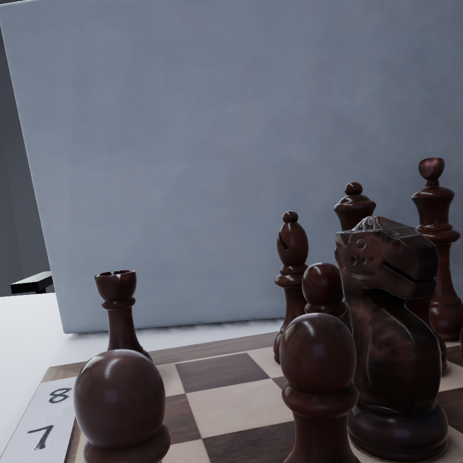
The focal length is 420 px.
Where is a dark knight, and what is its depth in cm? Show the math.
Location: (371, 290)
Edge pixels: (384, 217), (398, 462)
Apparent size = √((398 - 384)² + (462 - 217)²) = 245 px
Actual size ≈ 7.1 cm
Distance from the camera = focal length × actual size / apparent size = 420 × 7.1 / 245 = 12.2 cm
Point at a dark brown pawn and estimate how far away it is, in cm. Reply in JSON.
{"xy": [328, 459], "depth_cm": 9.0}
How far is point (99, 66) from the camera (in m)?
0.29
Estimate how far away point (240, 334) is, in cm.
31.1
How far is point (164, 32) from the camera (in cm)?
28.4
